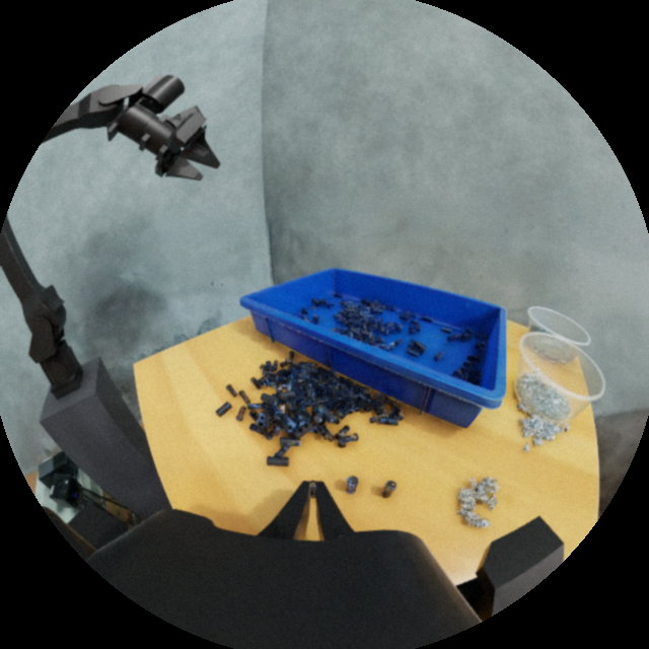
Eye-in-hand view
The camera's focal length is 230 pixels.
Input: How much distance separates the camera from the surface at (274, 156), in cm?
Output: 72.0 centimetres.
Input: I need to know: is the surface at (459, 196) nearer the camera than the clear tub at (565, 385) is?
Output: No.
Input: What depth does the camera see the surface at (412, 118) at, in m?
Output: 0.361 metres.
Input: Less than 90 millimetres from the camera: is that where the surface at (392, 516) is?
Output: No.
